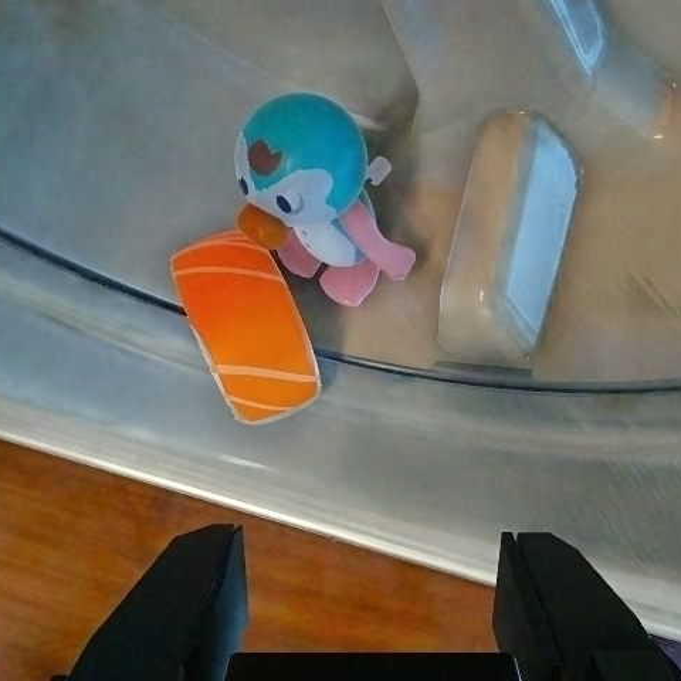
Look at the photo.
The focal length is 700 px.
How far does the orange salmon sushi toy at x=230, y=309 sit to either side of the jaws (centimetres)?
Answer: 3.8 cm left
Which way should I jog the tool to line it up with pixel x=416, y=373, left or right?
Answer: right
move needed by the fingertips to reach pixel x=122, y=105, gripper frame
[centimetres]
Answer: 7.7 cm left, then 8.7 cm up, then 11.1 cm forward
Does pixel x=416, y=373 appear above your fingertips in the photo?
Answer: yes
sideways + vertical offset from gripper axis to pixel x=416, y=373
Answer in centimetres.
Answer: 1.4 cm right, then 1.1 cm up
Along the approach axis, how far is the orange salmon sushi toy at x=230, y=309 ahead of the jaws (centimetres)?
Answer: 6.3 cm
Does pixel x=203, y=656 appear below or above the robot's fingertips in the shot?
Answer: below
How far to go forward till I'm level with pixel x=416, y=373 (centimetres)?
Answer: 7.8 cm
